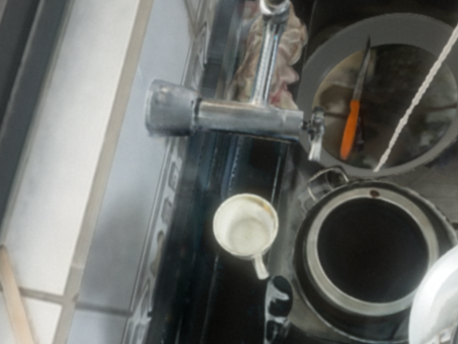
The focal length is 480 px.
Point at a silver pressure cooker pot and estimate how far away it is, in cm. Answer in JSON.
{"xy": [347, 244], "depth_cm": 65.3}
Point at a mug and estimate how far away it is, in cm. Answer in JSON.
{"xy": [244, 236], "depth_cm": 61.9}
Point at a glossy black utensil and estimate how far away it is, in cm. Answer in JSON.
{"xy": [275, 290], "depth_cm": 59.3}
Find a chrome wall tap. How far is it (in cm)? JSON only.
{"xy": [183, 119], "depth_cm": 40.9}
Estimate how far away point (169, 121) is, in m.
0.41
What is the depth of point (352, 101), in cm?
77.2
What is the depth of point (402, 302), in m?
0.61
